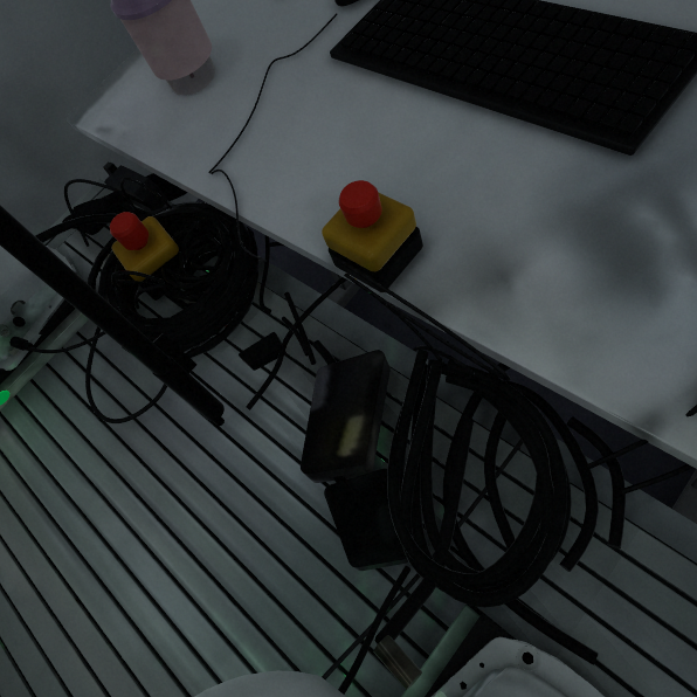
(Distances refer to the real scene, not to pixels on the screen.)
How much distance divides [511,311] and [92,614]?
54.5 cm

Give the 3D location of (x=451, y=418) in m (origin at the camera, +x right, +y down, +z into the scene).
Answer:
(0.109, 0.073, 0.649)

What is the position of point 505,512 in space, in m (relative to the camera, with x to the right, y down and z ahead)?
(0.151, 0.158, 0.599)

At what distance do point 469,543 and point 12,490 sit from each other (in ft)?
1.835

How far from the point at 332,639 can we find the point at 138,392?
38.2 cm

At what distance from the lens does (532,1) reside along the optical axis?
2.529 feet

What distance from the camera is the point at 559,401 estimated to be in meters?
1.399

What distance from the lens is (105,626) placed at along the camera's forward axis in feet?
2.081

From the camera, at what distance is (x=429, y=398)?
0.608m

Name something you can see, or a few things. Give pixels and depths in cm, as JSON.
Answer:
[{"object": "keyboard", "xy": [517, 66], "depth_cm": 72.5}, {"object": "emergency stop button", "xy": [143, 237], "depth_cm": 76.1}]

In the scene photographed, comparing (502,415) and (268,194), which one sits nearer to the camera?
(502,415)

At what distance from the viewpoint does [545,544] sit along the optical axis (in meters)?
0.532

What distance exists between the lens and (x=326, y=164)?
75.8 cm

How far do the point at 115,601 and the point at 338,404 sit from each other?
326 mm

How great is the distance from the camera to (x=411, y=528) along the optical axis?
1.866 ft

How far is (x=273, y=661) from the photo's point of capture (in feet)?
1.910

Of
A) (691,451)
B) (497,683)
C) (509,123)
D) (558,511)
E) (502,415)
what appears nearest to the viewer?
(497,683)

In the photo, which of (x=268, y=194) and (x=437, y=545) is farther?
(x=268, y=194)
